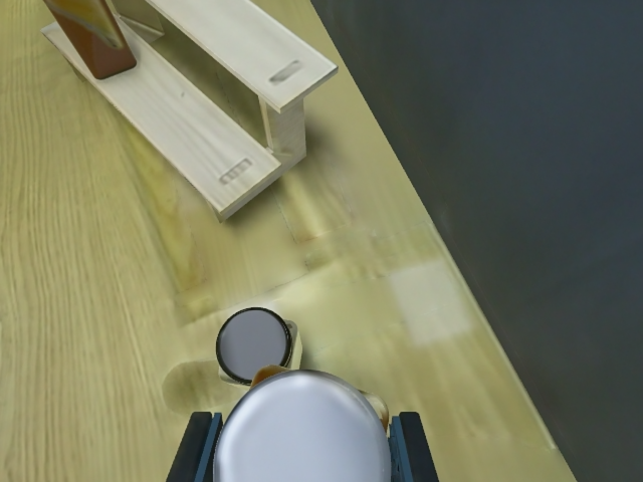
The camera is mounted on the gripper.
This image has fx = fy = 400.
What depth would a depth sensor at the camera report for the surface at (392,460)?
About 4.6 in

The surface at (145,111) is how far from the camera?
About 14.3 in

Give me the depth of the surface at (116,83).
About 14.8 in

Find the distance between the surface at (168,157) and the camera.
About 13.5 in

